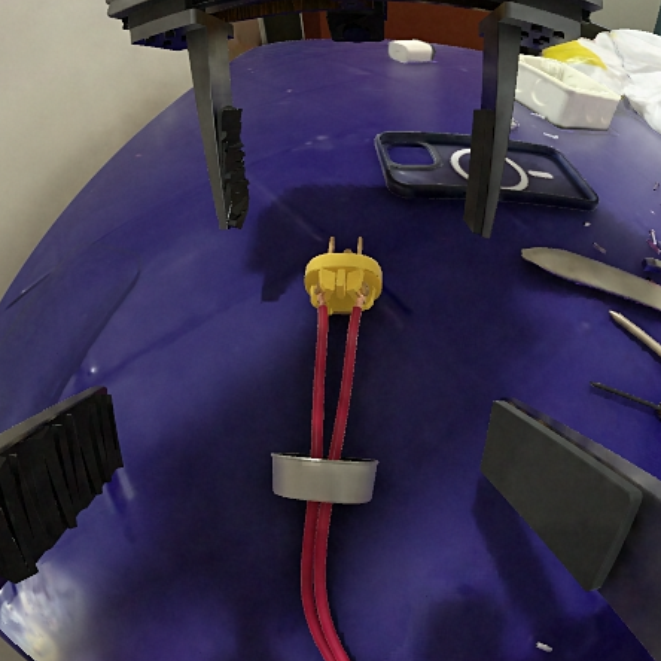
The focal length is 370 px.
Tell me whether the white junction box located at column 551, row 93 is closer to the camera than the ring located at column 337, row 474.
nope
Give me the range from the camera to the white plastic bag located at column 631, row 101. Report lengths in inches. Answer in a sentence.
The range from the camera to the white plastic bag located at column 631, row 101 is 12.9 inches.
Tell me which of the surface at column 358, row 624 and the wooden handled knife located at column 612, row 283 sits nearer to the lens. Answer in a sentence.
Checking the surface at column 358, row 624 against the wooden handled knife located at column 612, row 283, the one with less depth is the surface at column 358, row 624.
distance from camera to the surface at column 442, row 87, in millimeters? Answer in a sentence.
Along the camera's viewing axis, the surface at column 442, row 87 is 330 millimeters out.
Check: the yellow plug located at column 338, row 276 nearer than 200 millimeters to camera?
yep
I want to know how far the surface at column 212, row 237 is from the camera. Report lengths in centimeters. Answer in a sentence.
The z-distance from the camera to the surface at column 212, row 237 is 20.2 centimeters.
